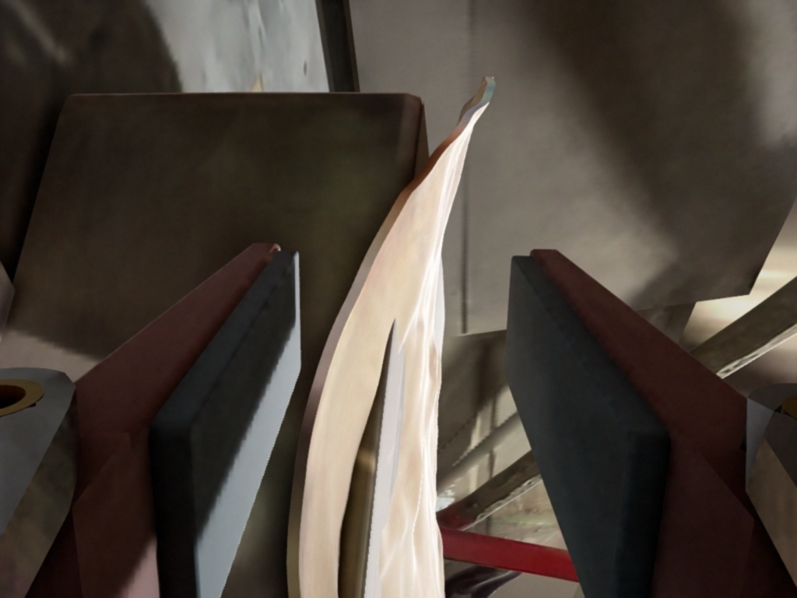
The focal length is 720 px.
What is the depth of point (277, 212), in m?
0.157
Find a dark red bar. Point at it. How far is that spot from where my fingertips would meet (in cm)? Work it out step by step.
Where the fingertips would meet: pixel (403, 314), depth ≈ 11.1 cm
Dark red bar: pixel (488, 546), depth ≈ 86.5 cm
Forward = object depth − fingertip depth = 86.5 − 11.1 = 75.4 cm
Right of the fingertips ≈ 10.7 cm
Down from the fingertips ≈ 29.6 cm
Distance = √(forward² + right² + down²) = √(75.4² + 10.7² + 29.6²) = 81.7 cm
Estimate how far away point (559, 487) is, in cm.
7.5
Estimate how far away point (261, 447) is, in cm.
8.1
